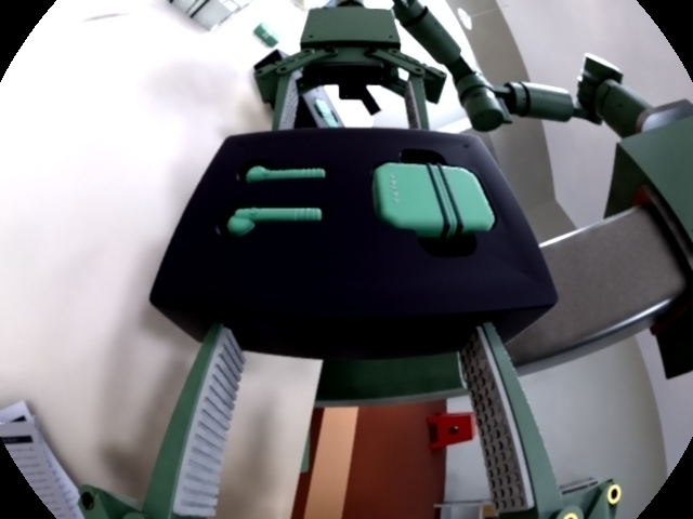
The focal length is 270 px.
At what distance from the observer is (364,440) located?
55.70 inches

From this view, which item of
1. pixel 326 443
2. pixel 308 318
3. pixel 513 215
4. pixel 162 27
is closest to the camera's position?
pixel 308 318

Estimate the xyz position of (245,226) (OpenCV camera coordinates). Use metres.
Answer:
(-0.042, -0.014, 0.106)

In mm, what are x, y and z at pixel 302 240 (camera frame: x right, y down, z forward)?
(-16, -7, 99)

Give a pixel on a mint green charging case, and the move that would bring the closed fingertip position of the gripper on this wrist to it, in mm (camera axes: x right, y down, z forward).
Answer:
(456, 211), offset (44, -44, -2)

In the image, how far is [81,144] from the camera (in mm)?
104

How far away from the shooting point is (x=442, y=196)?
0.367 feet

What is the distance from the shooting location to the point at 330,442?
1.178 metres

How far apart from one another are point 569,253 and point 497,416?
0.254 metres

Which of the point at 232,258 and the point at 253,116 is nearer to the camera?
the point at 232,258

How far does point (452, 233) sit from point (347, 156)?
0.213 feet

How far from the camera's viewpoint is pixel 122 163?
0.133 m

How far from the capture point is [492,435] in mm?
66

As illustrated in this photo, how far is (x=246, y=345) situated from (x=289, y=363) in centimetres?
12.1

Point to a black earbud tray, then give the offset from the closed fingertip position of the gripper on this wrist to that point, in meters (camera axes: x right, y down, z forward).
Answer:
[357, 276], offset (0.002, -0.018, -0.017)

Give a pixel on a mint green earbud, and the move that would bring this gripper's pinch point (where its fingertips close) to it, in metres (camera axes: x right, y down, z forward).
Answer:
(256,172), offset (-0.047, -0.066, 0.014)

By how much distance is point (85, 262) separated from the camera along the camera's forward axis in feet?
0.332

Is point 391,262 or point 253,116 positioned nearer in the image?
point 391,262

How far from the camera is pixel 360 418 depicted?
1.461 meters

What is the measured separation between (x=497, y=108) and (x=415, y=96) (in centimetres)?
31.8
